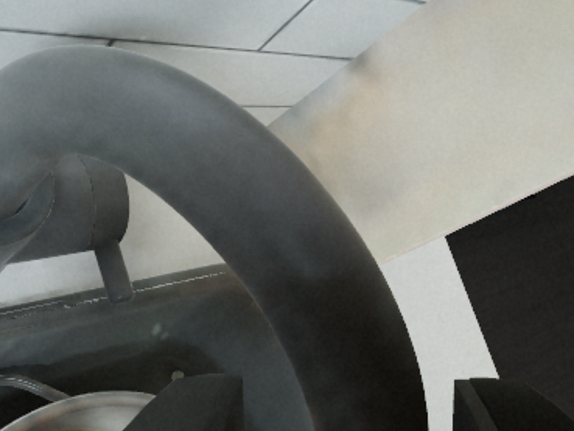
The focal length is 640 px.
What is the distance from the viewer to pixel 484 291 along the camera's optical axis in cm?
128.5

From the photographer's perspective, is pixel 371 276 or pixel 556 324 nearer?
pixel 371 276

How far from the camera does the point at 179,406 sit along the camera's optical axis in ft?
0.33

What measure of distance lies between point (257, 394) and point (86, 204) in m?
0.12

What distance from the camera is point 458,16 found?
0.20 m

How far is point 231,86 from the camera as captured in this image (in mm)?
226

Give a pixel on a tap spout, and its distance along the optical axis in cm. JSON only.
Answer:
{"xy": [106, 86], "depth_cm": 10.4}

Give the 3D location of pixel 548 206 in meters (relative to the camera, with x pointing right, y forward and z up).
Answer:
(0.667, 1.577, 0.024)

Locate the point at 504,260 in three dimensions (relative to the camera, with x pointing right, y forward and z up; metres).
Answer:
(0.480, 1.370, -0.099)

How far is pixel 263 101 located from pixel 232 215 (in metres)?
0.16

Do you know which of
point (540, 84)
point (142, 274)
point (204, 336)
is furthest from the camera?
point (204, 336)

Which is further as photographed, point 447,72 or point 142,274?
point 142,274

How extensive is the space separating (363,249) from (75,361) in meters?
0.18

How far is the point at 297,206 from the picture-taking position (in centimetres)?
9.5

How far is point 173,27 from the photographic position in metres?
0.18

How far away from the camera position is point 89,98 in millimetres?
105

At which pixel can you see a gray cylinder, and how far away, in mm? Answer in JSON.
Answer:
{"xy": [101, 176], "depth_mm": 192}

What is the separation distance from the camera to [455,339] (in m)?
0.32

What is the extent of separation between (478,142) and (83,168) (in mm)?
121
